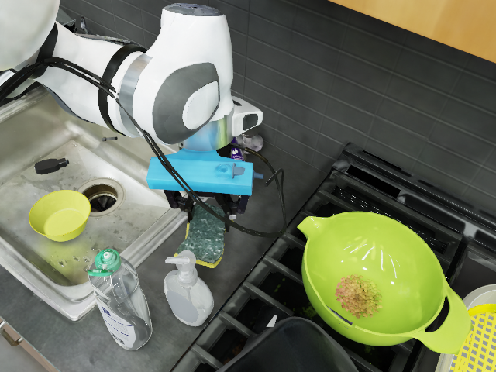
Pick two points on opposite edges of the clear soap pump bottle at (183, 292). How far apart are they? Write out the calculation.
Physical size ≈ 9.0 cm
Opposite edges: (166, 275), (207, 316)
Size in the image = √((207 - 166)² + (316 - 275)²) = 58 px
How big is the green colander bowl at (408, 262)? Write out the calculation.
Physical size ≈ 19.6 cm
Opposite edges: (301, 271), (450, 287)
Size in the image = √((450 - 301)² + (287 - 271)²) = 150 px
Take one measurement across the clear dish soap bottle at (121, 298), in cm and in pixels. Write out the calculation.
Physical size ≈ 6.7 cm
Opposite edges: (98, 307), (143, 291)
Size in the image = √((143 - 98)² + (307 - 291)²) = 48 px
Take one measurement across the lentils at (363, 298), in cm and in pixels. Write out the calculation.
Physical size ≈ 6.2 cm
Opposite edges: (341, 281), (376, 308)
Size in the image = √((376 - 341)² + (308 - 281)²) = 44 px
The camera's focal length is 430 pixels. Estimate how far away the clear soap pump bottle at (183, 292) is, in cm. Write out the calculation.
Depth = focal length × physical size / size in the image = 430 × 9.0 / 58 = 66.7 cm
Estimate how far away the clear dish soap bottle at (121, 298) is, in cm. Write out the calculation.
Depth = focal length × physical size / size in the image = 430 × 6.7 / 48 = 60.0 cm
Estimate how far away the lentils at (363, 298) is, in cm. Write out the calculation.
Depth = focal length × physical size / size in the image = 430 × 6.2 / 44 = 60.6 cm
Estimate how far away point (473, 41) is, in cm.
34.1
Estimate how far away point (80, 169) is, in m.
1.09
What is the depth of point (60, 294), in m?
0.72
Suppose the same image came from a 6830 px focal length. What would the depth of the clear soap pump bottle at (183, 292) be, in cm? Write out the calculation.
Depth = focal length × physical size / size in the image = 6830 × 9.0 / 58 = 1059.8 cm
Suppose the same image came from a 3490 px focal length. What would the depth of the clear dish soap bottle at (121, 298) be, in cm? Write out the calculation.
Depth = focal length × physical size / size in the image = 3490 × 6.7 / 48 = 487.1 cm
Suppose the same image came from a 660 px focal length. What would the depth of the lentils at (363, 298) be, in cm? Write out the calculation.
Depth = focal length × physical size / size in the image = 660 × 6.2 / 44 = 93.0 cm
